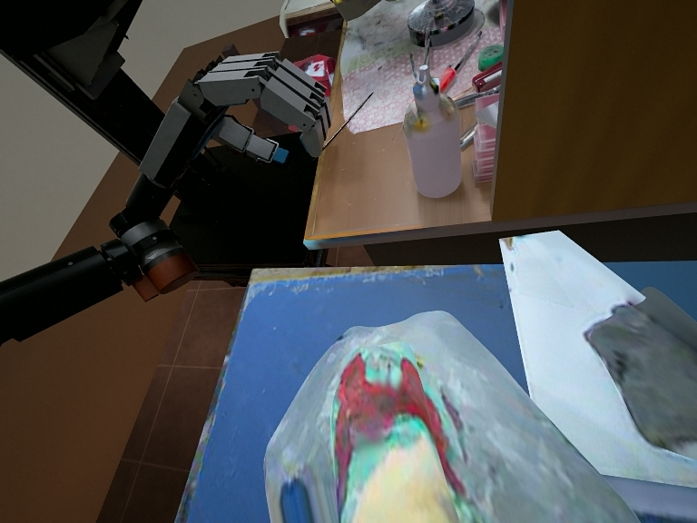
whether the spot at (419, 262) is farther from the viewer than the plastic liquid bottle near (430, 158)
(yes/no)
Yes
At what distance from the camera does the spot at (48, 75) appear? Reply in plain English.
In camera coordinates, the spot at (48, 75) has a depth of 25.7 inches.
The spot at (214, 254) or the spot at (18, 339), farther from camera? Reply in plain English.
Of the spot at (214, 254) and the spot at (18, 339), the one farther from the camera is the spot at (214, 254).
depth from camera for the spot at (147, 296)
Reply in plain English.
The depth at the spot at (147, 296) is 18.7 inches.
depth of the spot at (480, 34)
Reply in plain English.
The range from the camera to the spot at (480, 34) is 16.8 inches.
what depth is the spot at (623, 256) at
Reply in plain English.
The z-distance from the camera to the spot at (623, 256) is 13.5 inches.
